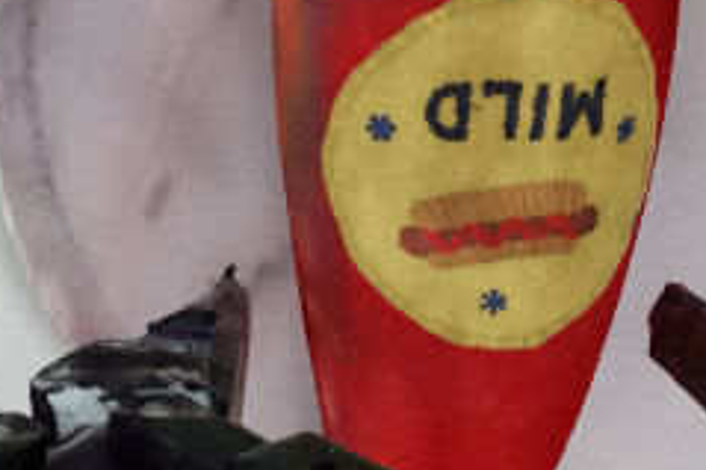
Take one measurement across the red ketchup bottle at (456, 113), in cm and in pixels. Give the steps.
Physical size ≈ 7.0 cm
Opposite edges: (274, 113), (663, 113)
Size in the image = 663 − 274 = 389 px
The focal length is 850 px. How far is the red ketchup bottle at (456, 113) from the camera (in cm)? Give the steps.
Distance from the camera = focal length × physical size ÷ size in the image = 850 × 7.0 ÷ 389 = 15.3 cm
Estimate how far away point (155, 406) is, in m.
0.102
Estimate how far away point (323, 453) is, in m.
0.080
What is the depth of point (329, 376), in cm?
18.4
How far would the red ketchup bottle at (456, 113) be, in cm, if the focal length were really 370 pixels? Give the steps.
Distance from the camera = focal length × physical size ÷ size in the image = 370 × 7.0 ÷ 389 = 6.7 cm
